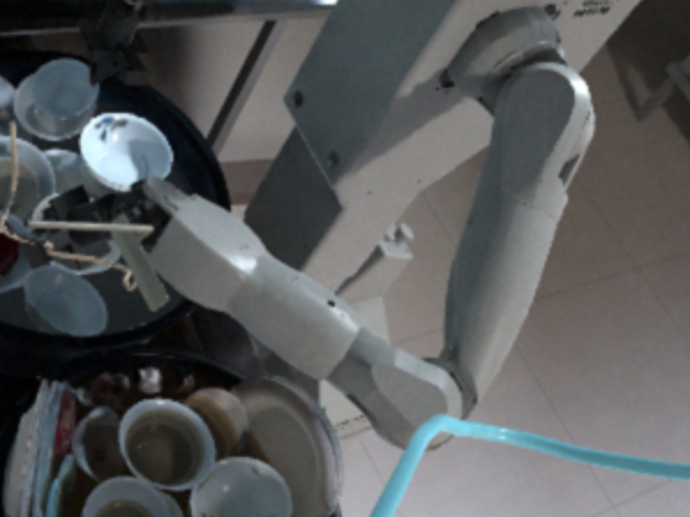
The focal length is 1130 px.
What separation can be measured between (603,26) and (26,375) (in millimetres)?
1016

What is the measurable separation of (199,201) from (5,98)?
0.585 m

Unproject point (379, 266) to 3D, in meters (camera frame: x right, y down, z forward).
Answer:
(0.068, 0.016, 2.258)

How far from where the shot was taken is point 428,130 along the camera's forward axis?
5.582 ft

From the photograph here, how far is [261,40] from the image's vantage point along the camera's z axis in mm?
2619

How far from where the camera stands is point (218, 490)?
1.668 meters

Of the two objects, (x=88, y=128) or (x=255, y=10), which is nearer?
(x=88, y=128)

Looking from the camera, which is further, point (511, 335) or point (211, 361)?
point (211, 361)

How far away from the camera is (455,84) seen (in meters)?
1.572

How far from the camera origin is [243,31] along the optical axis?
134.24 inches

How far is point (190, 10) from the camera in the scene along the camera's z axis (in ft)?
7.045

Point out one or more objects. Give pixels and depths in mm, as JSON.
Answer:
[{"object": "stained white bowl", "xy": [236, 499], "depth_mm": 1681}, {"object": "plate", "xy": [26, 423], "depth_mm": 1455}, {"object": "small bowl", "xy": [63, 84], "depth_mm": 1839}, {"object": "pale blue bowl", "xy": [58, 321], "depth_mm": 1690}, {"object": "large white bowl", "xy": [114, 146], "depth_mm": 1916}]

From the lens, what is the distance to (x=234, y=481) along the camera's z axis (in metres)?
1.677

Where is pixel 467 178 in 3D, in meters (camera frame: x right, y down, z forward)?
(0.369, -0.241, 3.452)

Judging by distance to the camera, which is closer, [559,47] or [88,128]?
[559,47]

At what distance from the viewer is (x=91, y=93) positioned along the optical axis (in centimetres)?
182.1

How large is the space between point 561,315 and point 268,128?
0.997 m

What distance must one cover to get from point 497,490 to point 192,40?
1.538 metres
